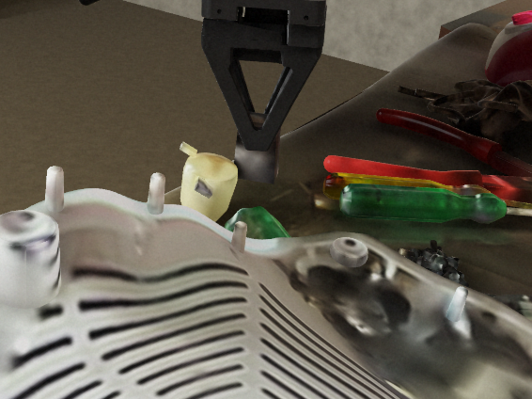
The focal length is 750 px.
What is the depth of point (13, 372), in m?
0.192
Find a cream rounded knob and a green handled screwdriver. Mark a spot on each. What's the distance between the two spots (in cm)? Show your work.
Cream rounded knob: at (209, 172), depth ≈ 41.6 cm
Green handled screwdriver: at (380, 204), depth ≈ 45.6 cm
Gap across the image ≈ 10.0 cm
Depth gap = 45.6 − 41.6 = 4.0 cm
Straight-line distance = √(gap across the image² + depth gap²) = √(10.0² + 4.0²) = 10.8 cm
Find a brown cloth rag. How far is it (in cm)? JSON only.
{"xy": [494, 103], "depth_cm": 60.7}
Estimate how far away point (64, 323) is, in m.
0.208
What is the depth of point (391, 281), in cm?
32.1
